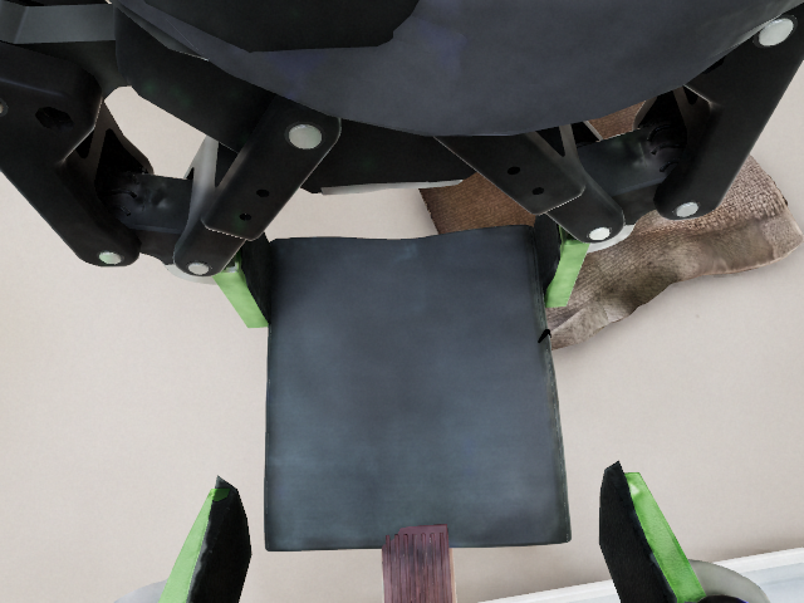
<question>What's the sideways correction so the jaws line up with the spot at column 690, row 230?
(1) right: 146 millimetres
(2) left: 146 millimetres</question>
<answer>1</answer>
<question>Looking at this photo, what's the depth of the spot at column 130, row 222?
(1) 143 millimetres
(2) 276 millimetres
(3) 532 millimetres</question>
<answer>1</answer>
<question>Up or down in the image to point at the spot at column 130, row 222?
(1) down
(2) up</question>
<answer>2</answer>
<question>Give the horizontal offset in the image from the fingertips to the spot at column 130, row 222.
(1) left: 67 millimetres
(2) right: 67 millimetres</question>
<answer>1</answer>
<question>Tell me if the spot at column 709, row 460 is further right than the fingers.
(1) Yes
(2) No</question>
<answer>1</answer>
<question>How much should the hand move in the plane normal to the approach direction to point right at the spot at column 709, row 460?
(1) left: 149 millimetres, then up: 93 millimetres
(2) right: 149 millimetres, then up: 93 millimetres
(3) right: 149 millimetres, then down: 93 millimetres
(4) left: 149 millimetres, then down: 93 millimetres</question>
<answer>3</answer>
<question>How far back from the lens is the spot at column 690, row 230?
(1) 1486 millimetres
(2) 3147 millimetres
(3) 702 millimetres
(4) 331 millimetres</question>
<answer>4</answer>
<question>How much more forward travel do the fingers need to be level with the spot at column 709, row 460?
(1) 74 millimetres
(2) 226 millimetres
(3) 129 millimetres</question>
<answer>3</answer>
